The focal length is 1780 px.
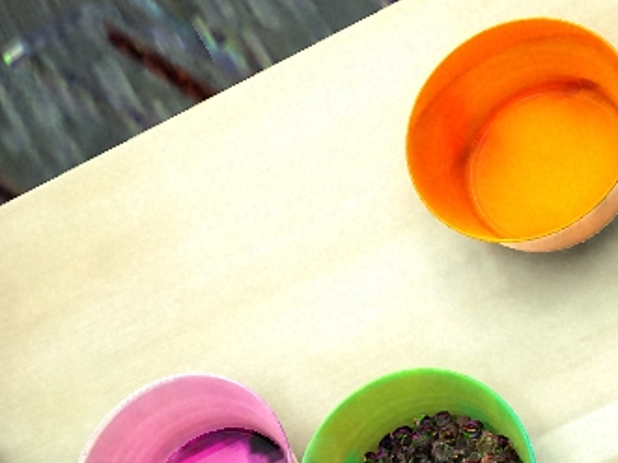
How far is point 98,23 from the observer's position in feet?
7.671

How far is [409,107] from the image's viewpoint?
3.081 ft

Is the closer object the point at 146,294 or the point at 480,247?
the point at 480,247

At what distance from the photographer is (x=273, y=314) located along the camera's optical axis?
0.928 meters

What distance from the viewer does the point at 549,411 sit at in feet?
2.773

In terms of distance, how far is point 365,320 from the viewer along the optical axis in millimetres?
905

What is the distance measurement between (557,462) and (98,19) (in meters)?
1.603

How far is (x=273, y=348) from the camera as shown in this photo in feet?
3.022

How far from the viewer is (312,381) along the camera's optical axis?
2.967 feet

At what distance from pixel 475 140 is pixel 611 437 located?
6.86 inches

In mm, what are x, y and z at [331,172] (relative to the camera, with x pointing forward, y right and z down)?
(945, 12, -31)

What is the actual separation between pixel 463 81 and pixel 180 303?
197 millimetres

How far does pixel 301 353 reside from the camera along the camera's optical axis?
913mm

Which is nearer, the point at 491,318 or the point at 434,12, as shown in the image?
the point at 491,318

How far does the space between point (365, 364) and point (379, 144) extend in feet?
0.398

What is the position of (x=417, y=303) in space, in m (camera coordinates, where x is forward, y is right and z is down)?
(0.896, 0.055, 0.036)

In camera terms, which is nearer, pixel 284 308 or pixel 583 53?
pixel 583 53

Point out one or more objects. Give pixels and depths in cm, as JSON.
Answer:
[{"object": "green bowl", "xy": [365, 407], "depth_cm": 84.2}, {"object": "orange bowl", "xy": [544, 131], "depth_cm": 89.7}]
